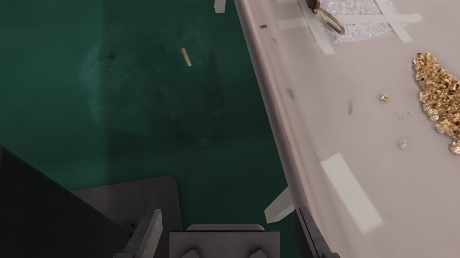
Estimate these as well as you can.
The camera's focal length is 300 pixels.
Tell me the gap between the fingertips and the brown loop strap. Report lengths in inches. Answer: Approximately 11.7 inches.
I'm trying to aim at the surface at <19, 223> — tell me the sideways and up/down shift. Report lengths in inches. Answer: Move 9.7 inches to the left and 4.3 inches down.
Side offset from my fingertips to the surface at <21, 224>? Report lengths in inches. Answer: My estimate is 9.7 inches to the left.
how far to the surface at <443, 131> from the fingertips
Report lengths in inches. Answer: Around 10.4 inches, I'd say.
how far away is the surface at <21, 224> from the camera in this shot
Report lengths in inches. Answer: About 13.8 inches.
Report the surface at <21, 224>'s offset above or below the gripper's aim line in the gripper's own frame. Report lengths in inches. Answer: Moving 4.5 inches down aligns it.
